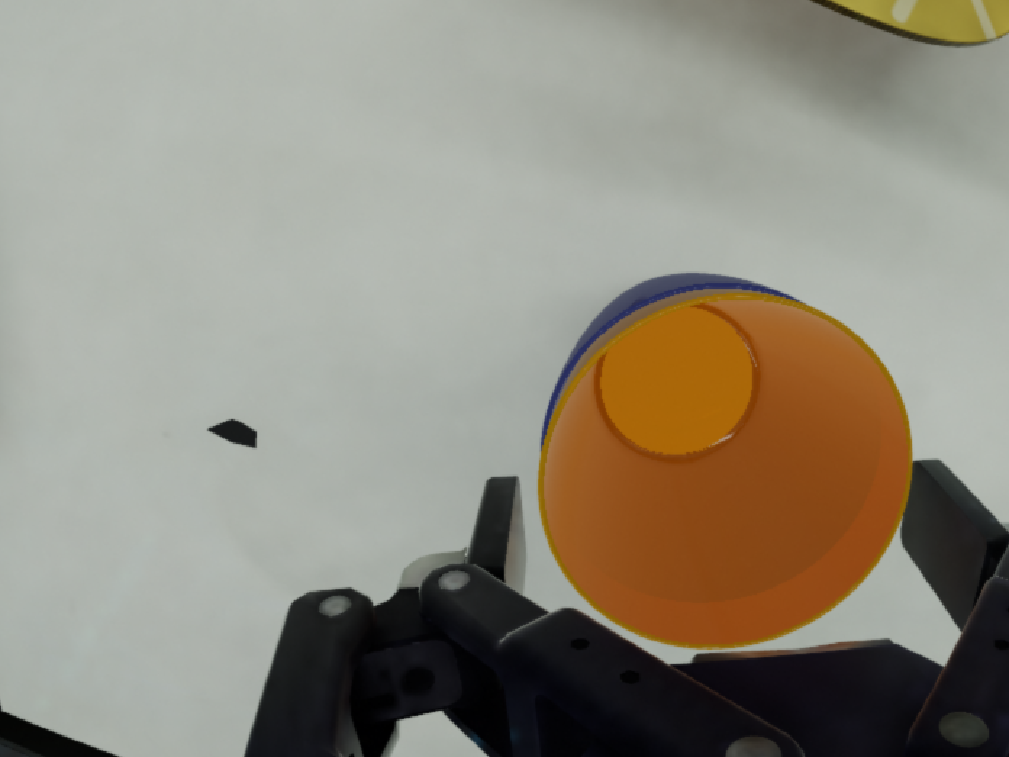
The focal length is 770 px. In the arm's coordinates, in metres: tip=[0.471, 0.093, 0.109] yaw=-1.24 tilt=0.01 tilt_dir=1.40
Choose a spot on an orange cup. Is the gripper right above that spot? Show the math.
Orange cup: pixel (699, 456)
Going straight down, the gripper lands at: (680, 398)
Gap right in the picture: about 0.006 m
Gap up in the picture: about -0.018 m
Picture right, in the arm's axes = (cos(yaw), sin(yaw)) = (cos(-1.24), sin(-1.24)) = (0.325, -0.946)
Picture up, in the arm's axes = (-sin(yaw), cos(yaw)) = (0.946, 0.325)
Move = gap right * picture right + gap up * picture up = 0.006 * (0.325, -0.946) + (-0.018) * (0.946, 0.325) = (-0.015, -0.012) m
Goal = tip + move = (0.471, 0.093) + (-0.015, -0.012) = (0.456, 0.081) m
Length of the move = sqrt((-0.015)^2 + (-0.012)^2) = 0.019 m
Lined up (within 0.02 m)? 0.019 < 0.02, so yes
